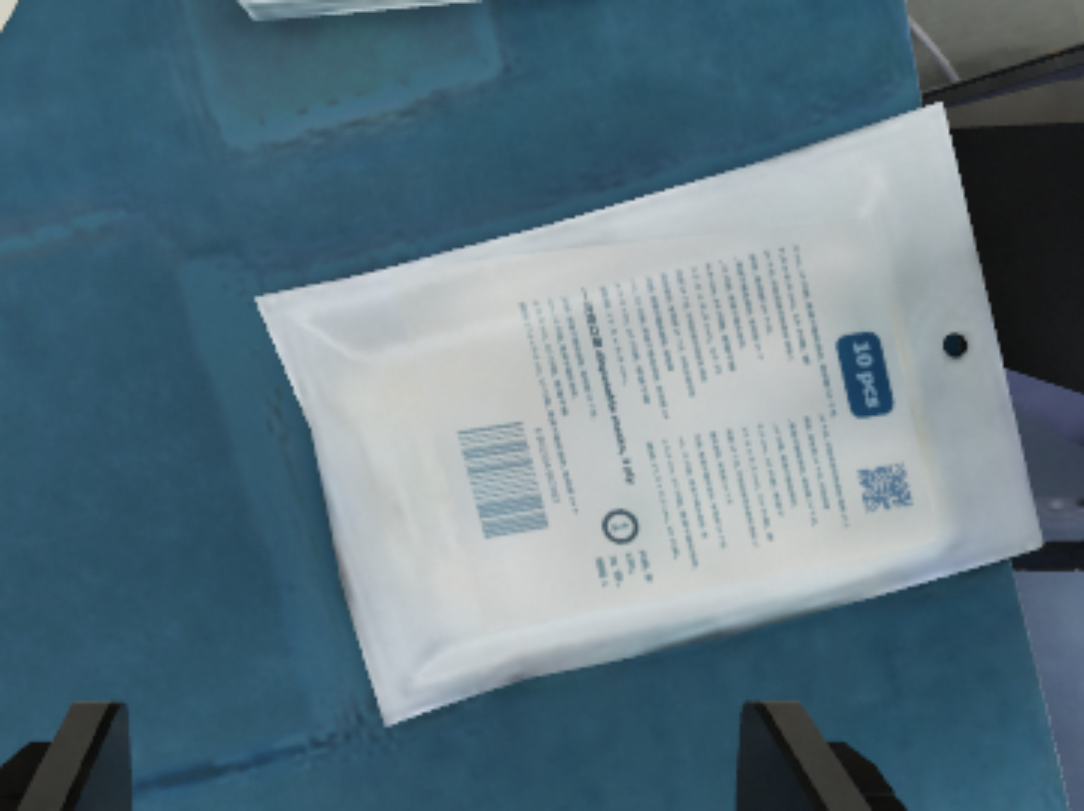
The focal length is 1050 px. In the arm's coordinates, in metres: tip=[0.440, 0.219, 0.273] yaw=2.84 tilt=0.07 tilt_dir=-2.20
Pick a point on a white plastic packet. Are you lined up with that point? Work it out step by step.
White plastic packet: at (510, 432)
Where the gripper would land: (392, 393)
Gap right in the picture: about 0.042 m
Gap up in the picture: about -0.015 m
Picture right, in the arm's axes = (cos(yaw), sin(yaw)) = (cos(2.84), sin(2.84)) = (-0.955, 0.297)
Picture up, in the arm's axes = (-sin(yaw), cos(yaw)) = (-0.297, -0.955)
Move = gap right * picture right + gap up * picture up = 0.042 * (-0.955, 0.297) + (-0.015) * (-0.297, -0.955) = (-0.036, 0.027) m
Target = tip + move = (0.440, 0.219) + (-0.036, 0.027) = (0.404, 0.246) m
Length of the move = sqrt((-0.036)^2 + 0.027^2) = 0.045 m
Lined up (within 0.02 m)? 0.045 >= 0.02, so no
